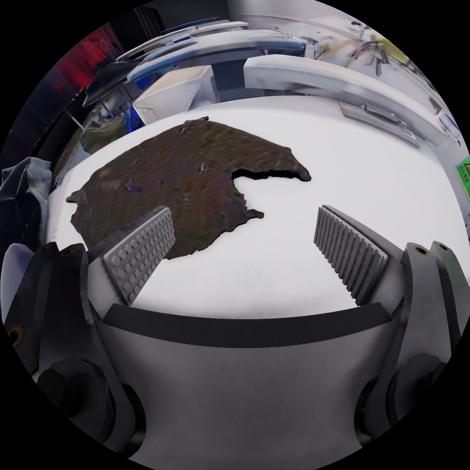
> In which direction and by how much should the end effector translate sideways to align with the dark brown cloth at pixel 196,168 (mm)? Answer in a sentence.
Laterally, the dark brown cloth at pixel 196,168 lies away from the gripper tips by 66 mm to the left.
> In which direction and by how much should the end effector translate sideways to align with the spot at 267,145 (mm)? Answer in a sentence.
Laterally, the spot at 267,145 lies away from the gripper tips by 35 mm to the right.
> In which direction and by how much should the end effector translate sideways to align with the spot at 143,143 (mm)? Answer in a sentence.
Laterally, the spot at 143,143 lies away from the gripper tips by 195 mm to the left.
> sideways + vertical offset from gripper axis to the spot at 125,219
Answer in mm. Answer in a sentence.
To line the gripper up with the spot at 125,219 in its own frame, it should move 180 mm to the left and 39 mm down.
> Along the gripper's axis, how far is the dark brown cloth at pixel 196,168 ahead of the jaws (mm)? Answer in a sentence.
The forward offset of the dark brown cloth at pixel 196,168 from the gripper's fingertips along the gripper's axis is 144 mm.
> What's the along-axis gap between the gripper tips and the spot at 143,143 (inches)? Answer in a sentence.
Along the gripper's pointing direction, the spot at 143,143 lies ahead of the fingertips by 8.4 in.
